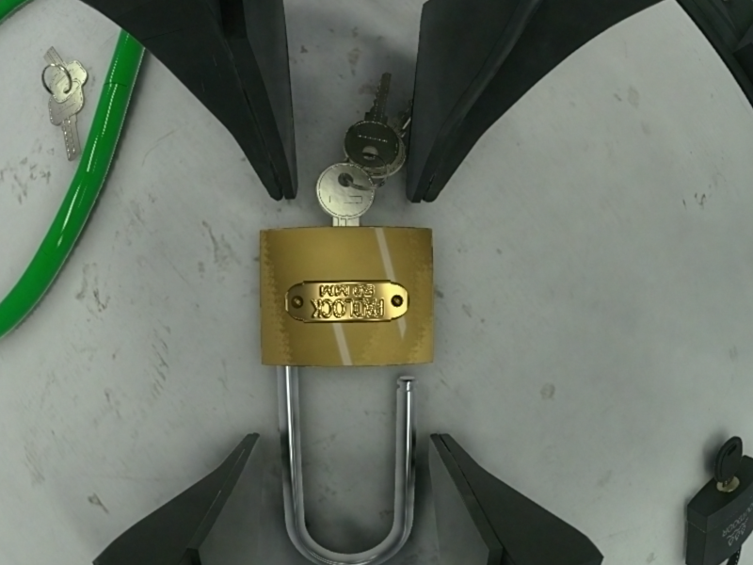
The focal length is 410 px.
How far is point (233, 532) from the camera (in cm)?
10.0
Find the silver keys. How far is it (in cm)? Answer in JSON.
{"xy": [332, 196], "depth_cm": 13.4}
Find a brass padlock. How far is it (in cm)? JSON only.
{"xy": [385, 282], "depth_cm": 12.8}
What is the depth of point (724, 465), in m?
0.135
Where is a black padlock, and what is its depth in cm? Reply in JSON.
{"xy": [719, 539], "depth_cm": 12.7}
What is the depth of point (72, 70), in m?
0.138
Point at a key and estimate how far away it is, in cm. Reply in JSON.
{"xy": [731, 449], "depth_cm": 13.7}
